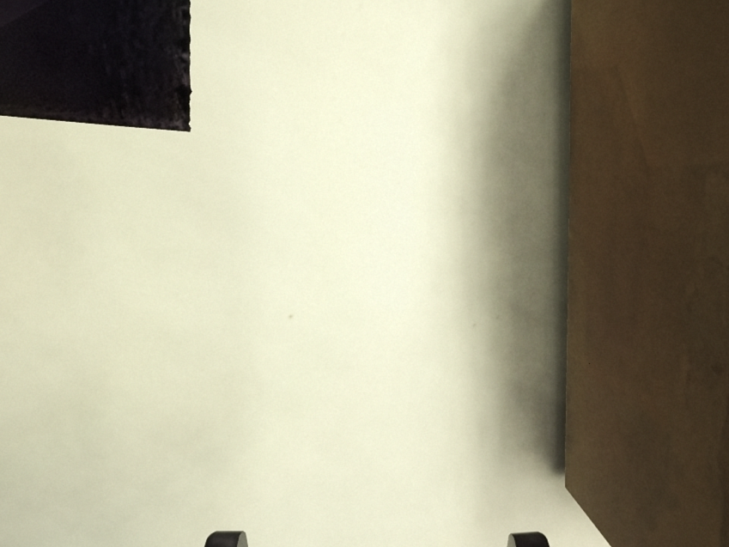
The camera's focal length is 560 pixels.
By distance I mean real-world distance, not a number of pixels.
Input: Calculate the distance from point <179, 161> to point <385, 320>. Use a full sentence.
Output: The Euclidean distance from point <179, 161> to point <385, 320> measures 9.8cm.
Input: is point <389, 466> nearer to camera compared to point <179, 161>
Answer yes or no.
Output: No.
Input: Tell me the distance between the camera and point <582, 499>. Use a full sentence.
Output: From the lens, point <582, 499> is about 26.1cm away.
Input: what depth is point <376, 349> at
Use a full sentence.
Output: The range from the camera to point <376, 349> is 23.2cm.
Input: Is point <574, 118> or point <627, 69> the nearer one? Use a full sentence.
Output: In this photo, of point <574, 118> and point <627, 69>, the one closer to the camera is point <627, 69>.
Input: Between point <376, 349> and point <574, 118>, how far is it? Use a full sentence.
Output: Between point <574, 118> and point <376, 349>, the distance is 11.5cm.
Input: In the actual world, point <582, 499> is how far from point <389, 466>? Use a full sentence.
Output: As the crow flies, point <582, 499> to point <389, 466> is 9.4cm.
